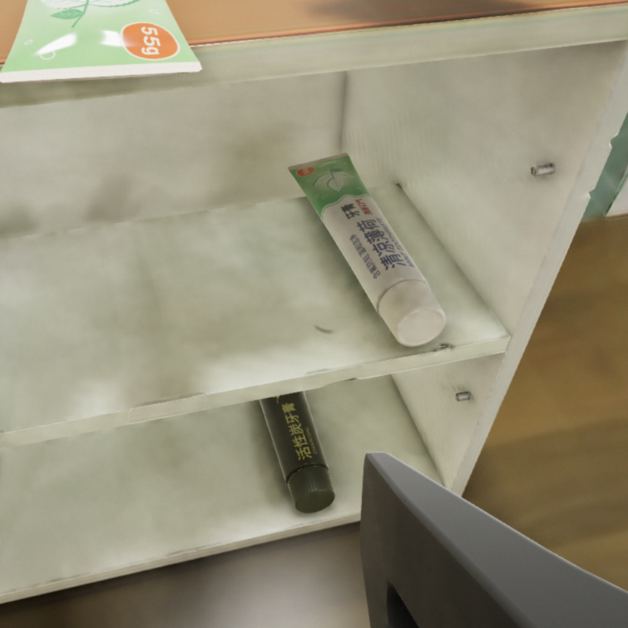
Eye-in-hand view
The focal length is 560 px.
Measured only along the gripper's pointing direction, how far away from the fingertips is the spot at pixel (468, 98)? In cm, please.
About 22.7 centimetres.
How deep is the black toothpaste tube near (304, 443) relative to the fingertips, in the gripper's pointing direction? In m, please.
About 0.265 metres.
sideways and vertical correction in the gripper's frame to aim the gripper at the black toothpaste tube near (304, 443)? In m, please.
Right 0.046 metres, down 0.166 metres.
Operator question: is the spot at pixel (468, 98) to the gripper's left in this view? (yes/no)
No.
